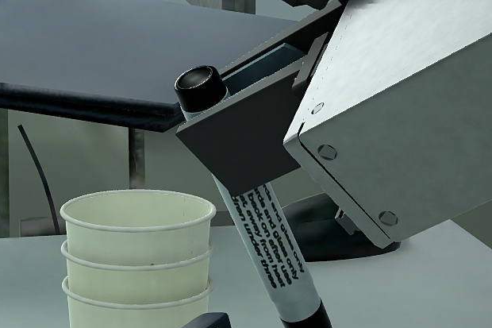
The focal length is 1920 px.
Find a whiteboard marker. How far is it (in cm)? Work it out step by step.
Position in the image: (264, 214)
Edge pixels: (247, 251), (291, 230)
Span in the image = √((291 - 247)² + (251 - 230)²) = 49 px
Physical span ≈ 1.6 cm
Depth = focal length × physical span / span in the image = 1920 × 1.6 / 49 = 62.7 cm
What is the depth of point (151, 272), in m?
0.92
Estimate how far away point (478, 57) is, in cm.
48.9
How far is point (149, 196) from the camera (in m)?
0.98
